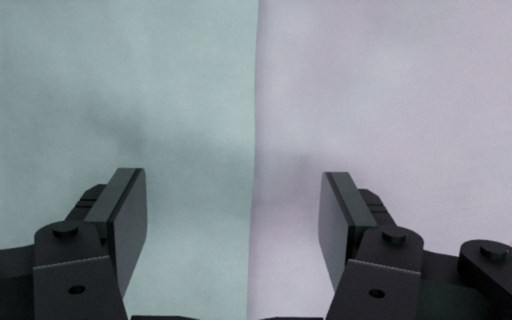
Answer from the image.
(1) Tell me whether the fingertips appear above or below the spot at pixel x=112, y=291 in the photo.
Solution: Above.
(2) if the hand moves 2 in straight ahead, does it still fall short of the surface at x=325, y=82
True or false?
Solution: False.
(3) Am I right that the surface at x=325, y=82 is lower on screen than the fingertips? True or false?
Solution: False.
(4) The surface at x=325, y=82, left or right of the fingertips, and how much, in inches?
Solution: Right: 1.1 in.
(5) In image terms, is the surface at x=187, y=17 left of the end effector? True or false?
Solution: True.
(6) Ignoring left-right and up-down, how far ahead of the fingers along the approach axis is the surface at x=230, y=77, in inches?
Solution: 0.7 in.
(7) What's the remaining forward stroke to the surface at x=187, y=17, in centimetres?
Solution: 2.0 cm.
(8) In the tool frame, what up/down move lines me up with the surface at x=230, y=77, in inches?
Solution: Up: 1.3 in.
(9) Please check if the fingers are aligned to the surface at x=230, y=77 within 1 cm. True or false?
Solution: False.
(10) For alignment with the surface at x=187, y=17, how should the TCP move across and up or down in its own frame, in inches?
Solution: Left: 0.5 in, up: 2.0 in.
